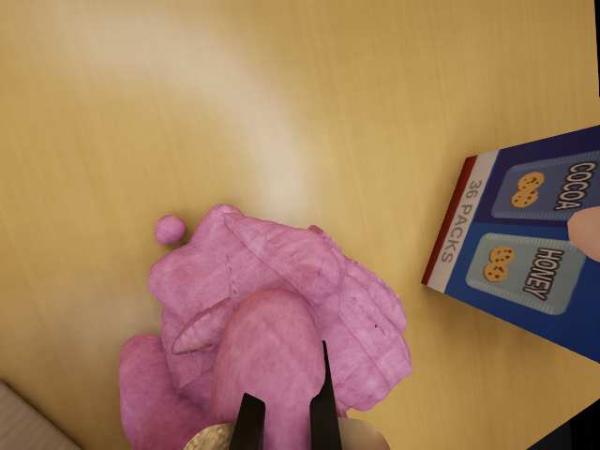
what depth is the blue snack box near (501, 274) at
The camera sees the blue snack box near (501, 274) at a depth of 17.2 cm.
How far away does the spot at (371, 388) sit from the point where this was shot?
The camera sees the spot at (371, 388) at a depth of 11.7 cm.
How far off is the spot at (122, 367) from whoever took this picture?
Judging by eye, the spot at (122, 367) is 12.6 cm from the camera.
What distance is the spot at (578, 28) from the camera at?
The estimated depth of the spot at (578, 28) from the camera is 27.4 cm.
